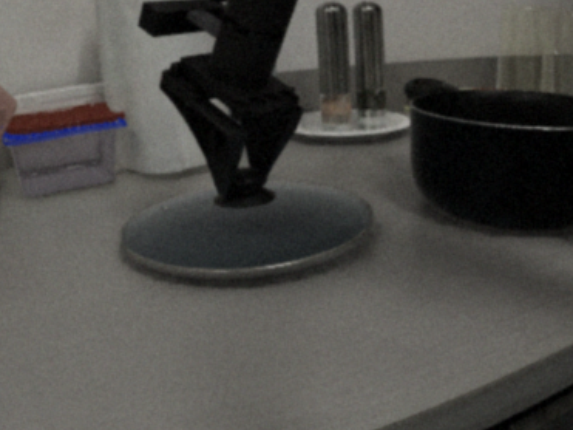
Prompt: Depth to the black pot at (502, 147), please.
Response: 46.1 centimeters

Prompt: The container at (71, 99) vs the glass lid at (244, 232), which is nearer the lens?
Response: the glass lid

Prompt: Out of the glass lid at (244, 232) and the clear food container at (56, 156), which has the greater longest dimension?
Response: the glass lid

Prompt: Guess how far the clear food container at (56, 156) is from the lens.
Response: 73.3 centimeters

